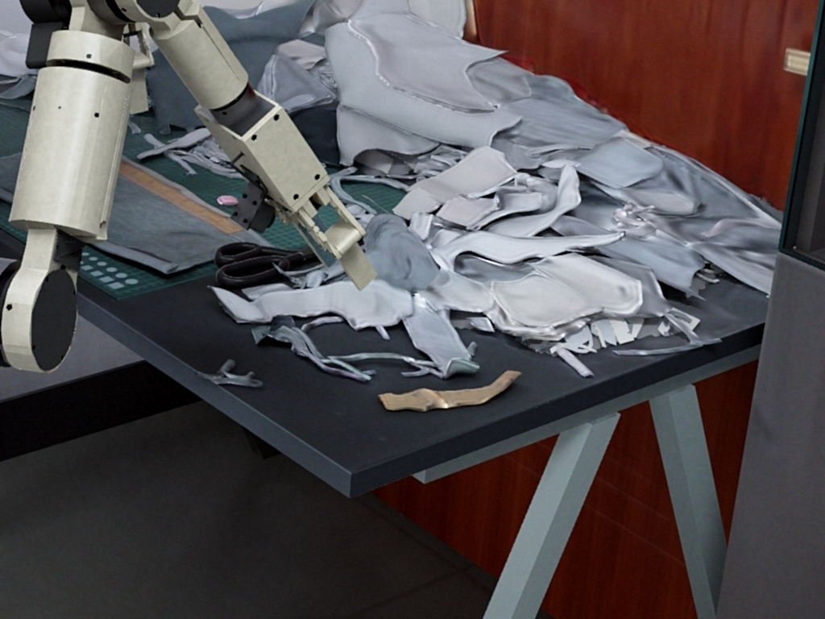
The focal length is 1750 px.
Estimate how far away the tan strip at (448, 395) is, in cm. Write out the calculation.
Actual size ≈ 12.2 cm
Endpoints: (385, 407), (509, 384)
Size in pixels = √((509 - 385)² + (407 - 384)²) = 126 px
Distance = focal length × actual size / size in pixels = 1750 × 12.2 / 126 = 169.4 cm
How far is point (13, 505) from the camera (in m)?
2.829
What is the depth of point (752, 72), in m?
2.113
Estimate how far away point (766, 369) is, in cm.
171.8
